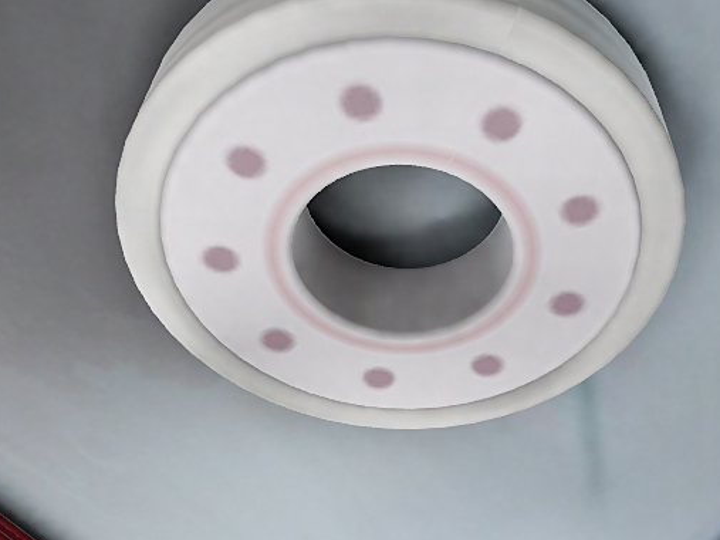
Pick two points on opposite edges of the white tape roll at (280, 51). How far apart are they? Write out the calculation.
Real span ≈ 5.1 cm
Edges: (156, 72), (661, 302)
Apparent span = √((661 - 156)² + (302 - 72)²) = 555 px
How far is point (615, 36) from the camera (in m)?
0.078
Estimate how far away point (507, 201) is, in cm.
8.0
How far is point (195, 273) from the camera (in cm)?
8.6
